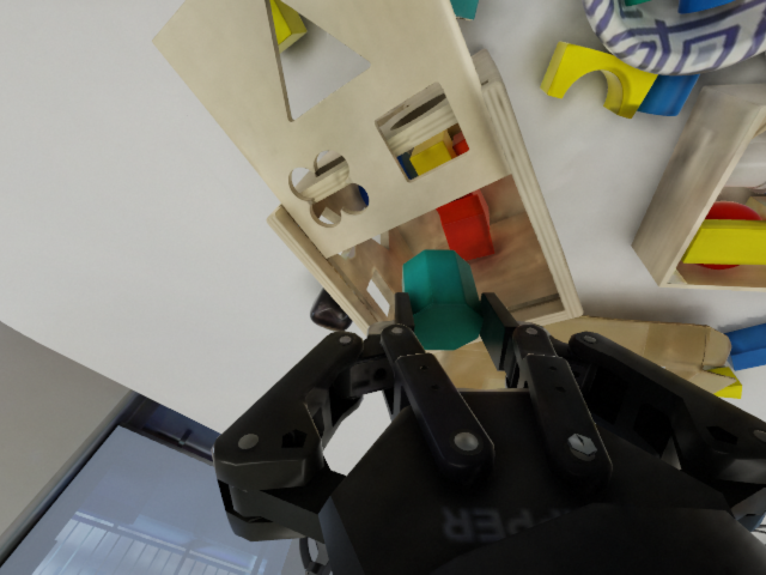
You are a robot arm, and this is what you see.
Input: Range to the yellow arch block seen at (583, 61) (inches)?
Output: About 8.4 inches.
Input: Which way, and how far, should the hand shift sideways to be centered on the yellow arch block seen at (583, 61) (inches)?
Output: Right by 3.9 inches.
Input: the flat yellow block seen at (706, 242) or the blue block seen at (754, 339) closer to fingers
Output: The flat yellow block.
Input: Which vertical way does the arm shift, in its camera's picture, to aim straight at the yellow arch block seen at (583, 61)?
Output: Up.
